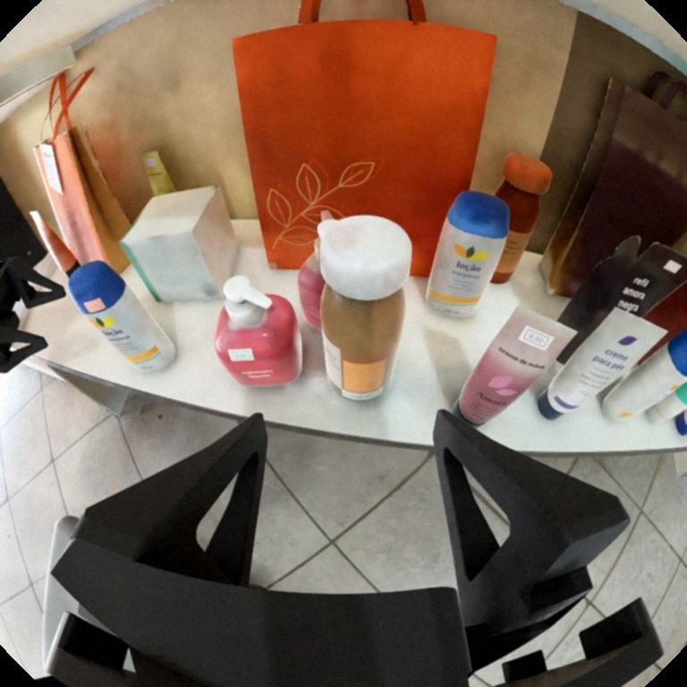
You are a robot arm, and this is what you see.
Distance from the claw tips to the pink pump bottle at column 250, row 348 is estimated at 0.141 m.
The gap between the jaw tips and the white bottle at column 129, row 334 is about 0.236 m.
The gripper is lined up with the pink cosmetic tube at column 528, row 351 once it moves 0.107 m to the right and 0.001 m up.
